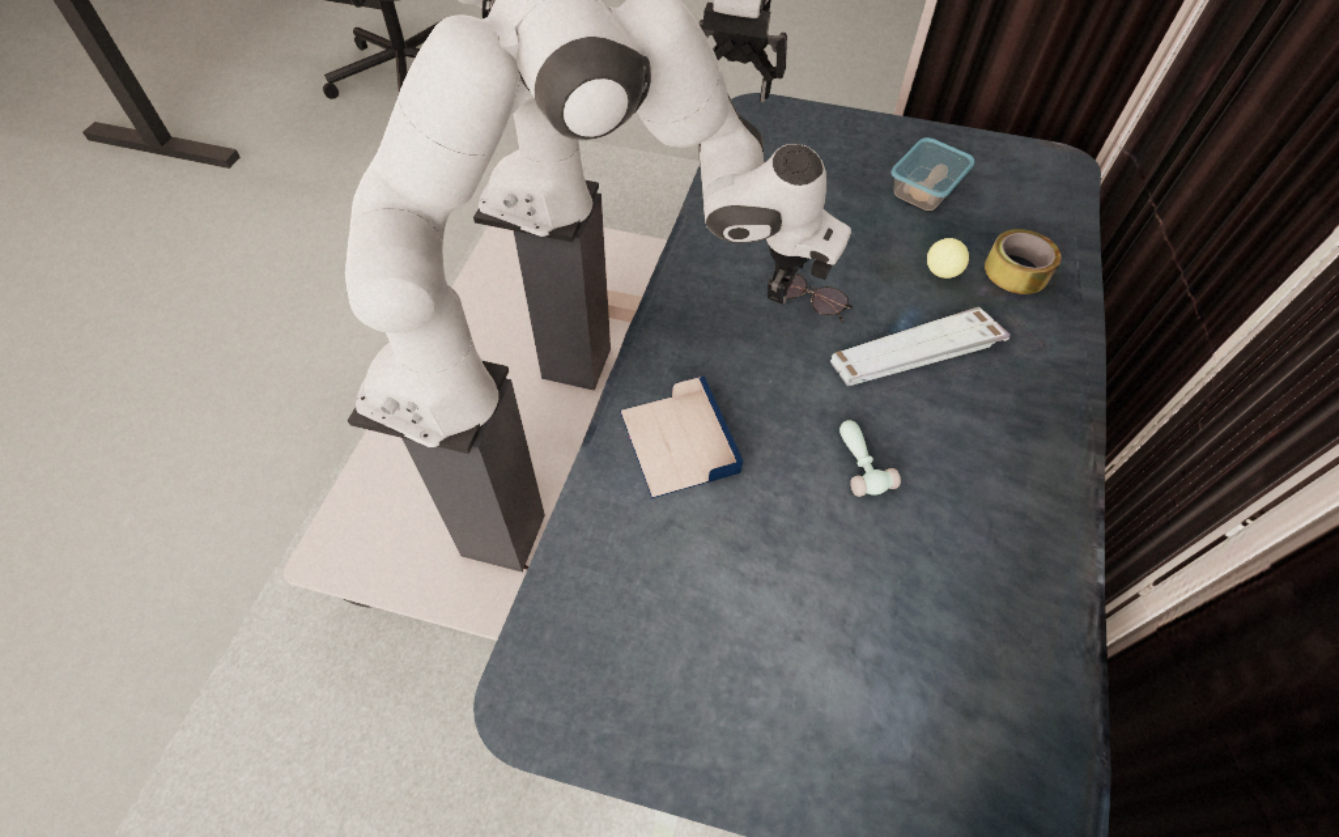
Q1. Tell me: the yellow tape roll at (1036, 280) or the light green toy hammer at (853, 436), which is nearer the camera? Answer in a sentence.
A1. Between the yellow tape roll at (1036, 280) and the light green toy hammer at (853, 436), the one that comes first in depth is the light green toy hammer.

Q2. Tell me the width of the yellow tape roll at (1036, 280) in the real world. In feet, please. Answer in a sentence.
A2. The width of the yellow tape roll at (1036, 280) is 0.4 ft.

